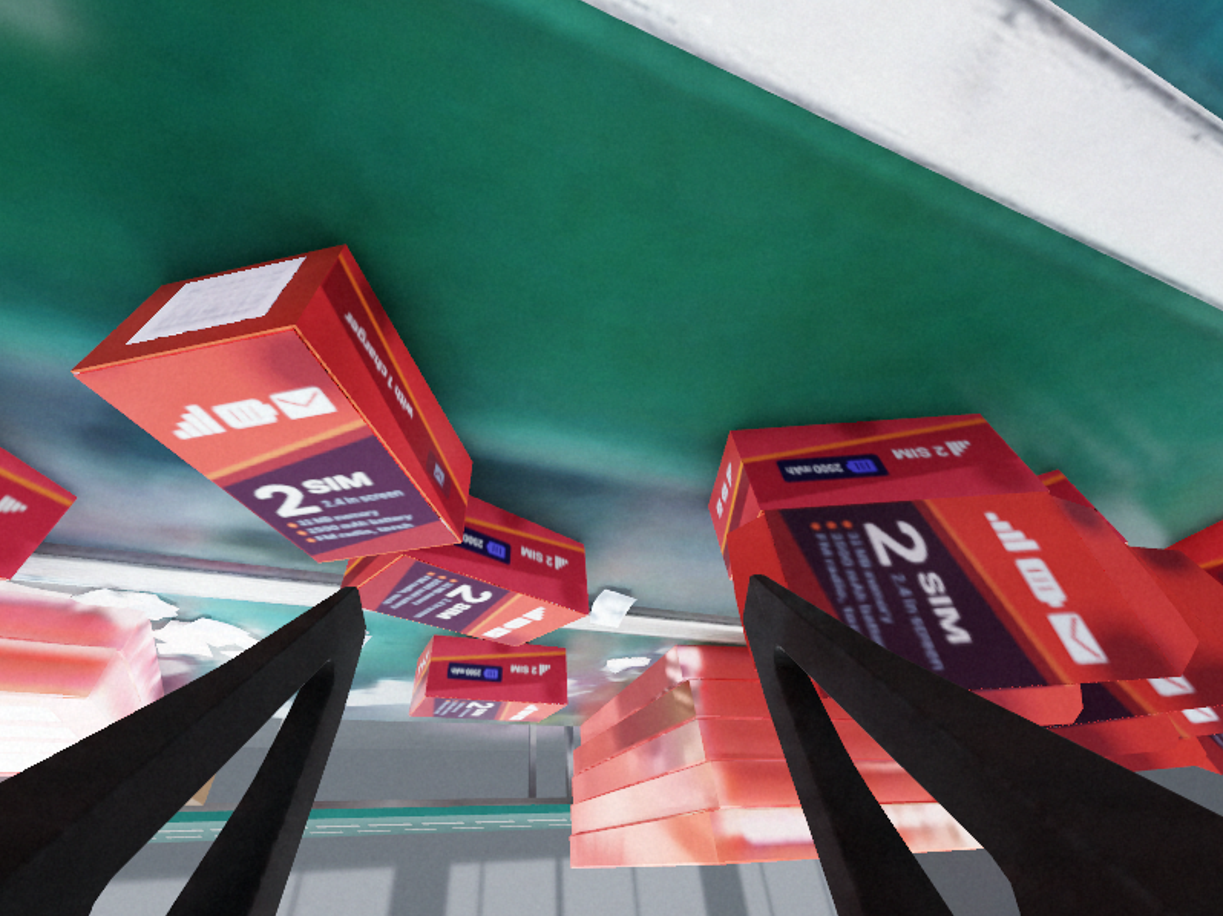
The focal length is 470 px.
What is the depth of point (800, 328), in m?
0.217
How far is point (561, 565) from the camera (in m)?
0.325
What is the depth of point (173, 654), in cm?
46.9
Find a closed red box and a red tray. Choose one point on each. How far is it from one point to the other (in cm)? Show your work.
Closed red box: at (368, 440), depth ≈ 18.0 cm
Red tray: at (719, 737), depth ≈ 45.1 cm
Difference in the image plane ≈ 38.3 cm
Depth difference = 45.1 − 18.0 = 27.1 cm
Straight-line distance = √(difference in the image plane² + depth difference²) = √(38.3² + 27.1²) = 46.9 cm
